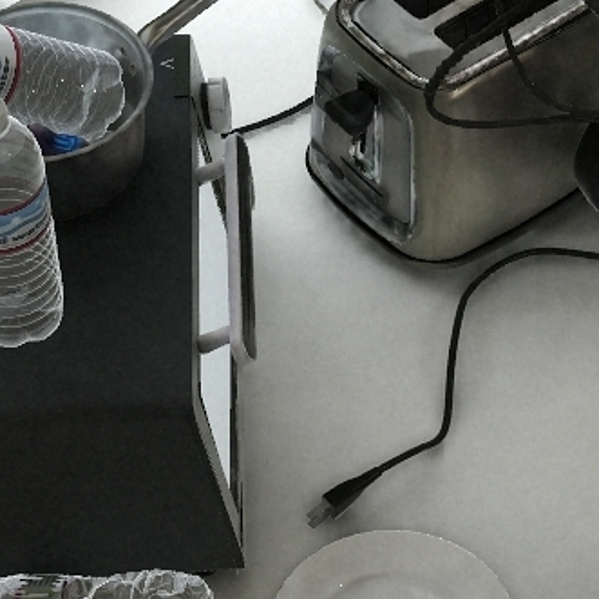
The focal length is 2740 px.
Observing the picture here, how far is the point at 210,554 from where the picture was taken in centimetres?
188.5

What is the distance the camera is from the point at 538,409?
2.009 meters

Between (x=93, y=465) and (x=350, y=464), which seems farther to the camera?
(x=350, y=464)

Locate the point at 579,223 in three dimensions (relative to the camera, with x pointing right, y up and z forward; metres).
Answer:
(0.218, 0.059, 2.128)

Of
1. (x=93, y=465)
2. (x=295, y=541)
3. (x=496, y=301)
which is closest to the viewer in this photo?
(x=93, y=465)

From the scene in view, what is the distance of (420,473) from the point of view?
1976mm

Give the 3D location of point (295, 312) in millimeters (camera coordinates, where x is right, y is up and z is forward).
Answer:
(-3, -10, 2081)

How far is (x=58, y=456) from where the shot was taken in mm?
1796

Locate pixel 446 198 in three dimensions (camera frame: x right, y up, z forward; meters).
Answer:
(0.109, 0.075, 2.032)

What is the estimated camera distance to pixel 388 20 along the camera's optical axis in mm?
2029

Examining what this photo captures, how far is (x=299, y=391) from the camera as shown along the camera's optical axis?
2.030 m

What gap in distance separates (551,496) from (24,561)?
37.9cm

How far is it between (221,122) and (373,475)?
28.1 cm

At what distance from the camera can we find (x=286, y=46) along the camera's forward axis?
227.1 cm

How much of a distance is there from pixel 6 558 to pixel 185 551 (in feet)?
0.404

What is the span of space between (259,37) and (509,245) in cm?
30.9

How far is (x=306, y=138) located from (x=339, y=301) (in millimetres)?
176

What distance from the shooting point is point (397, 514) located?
6.404 feet

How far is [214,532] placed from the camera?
186.6cm

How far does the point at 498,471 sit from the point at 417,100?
274 mm

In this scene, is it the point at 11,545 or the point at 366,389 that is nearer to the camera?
the point at 11,545

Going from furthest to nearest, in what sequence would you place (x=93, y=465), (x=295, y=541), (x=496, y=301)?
(x=496, y=301)
(x=295, y=541)
(x=93, y=465)

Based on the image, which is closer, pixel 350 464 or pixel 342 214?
pixel 350 464
